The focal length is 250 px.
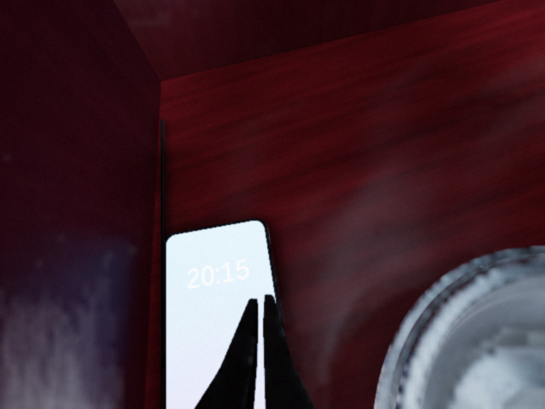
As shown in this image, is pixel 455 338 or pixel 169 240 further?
pixel 169 240

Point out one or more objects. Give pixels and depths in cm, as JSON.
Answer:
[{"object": "bowl", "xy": [383, 383], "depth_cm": 10.8}, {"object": "black phone cable", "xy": [163, 127], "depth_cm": 22.7}]

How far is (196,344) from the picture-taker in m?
0.15

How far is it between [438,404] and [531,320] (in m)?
0.07

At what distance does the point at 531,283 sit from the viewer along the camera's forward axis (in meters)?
0.12

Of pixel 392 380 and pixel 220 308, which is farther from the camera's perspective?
pixel 220 308

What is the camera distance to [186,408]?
0.472 ft

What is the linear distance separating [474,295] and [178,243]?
0.17m

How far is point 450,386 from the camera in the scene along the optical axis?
5.39 inches

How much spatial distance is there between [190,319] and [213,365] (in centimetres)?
3.0

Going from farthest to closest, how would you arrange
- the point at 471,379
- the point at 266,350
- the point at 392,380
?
the point at 471,379 → the point at 392,380 → the point at 266,350

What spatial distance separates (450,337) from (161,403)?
0.17 m

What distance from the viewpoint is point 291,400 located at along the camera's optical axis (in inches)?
2.29

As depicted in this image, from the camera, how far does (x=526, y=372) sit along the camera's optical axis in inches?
5.33

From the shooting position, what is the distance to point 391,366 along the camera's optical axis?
0.11 meters

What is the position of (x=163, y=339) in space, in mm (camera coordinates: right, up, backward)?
(-70, -86, -162)

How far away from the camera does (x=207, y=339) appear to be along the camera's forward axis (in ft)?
0.51

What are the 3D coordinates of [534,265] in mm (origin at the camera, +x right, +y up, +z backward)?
(118, -27, -115)
